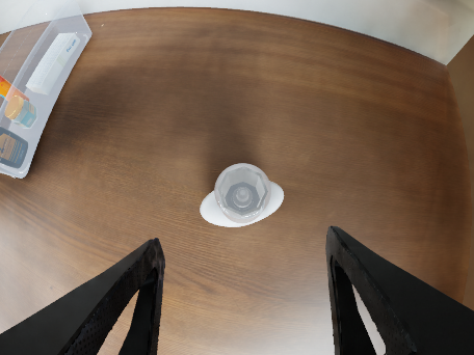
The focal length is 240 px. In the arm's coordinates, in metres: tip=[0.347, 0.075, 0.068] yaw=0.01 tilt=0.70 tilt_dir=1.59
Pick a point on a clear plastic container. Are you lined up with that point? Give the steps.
Clear plastic container: at (32, 77)
Where the gripper would land if it went straight down: (241, 239)
Offset right in the picture ~ -0.286 m
Offset up in the picture ~ 0.207 m
Picture right, in the arm's axes = (cos(yaw), sin(yaw)) = (cos(0.01), sin(0.01)) = (1.000, 0.010)
Picture up, in the arm's axes = (-sin(yaw), cos(yaw)) = (-0.010, 1.000)
Move = offset right * picture right + offset up * picture up = -0.286 * (1.000, 0.010) + 0.207 * (-0.010, 1.000) = (-0.288, 0.204) m
Goal = tip + move = (0.347, 0.075) + (-0.288, 0.204) = (0.059, 0.279) m
Length of the move = sqrt((-0.288)**2 + 0.204**2) = 0.353 m
Lined up (within 0.02 m)? 0.353 >= 0.02, so no
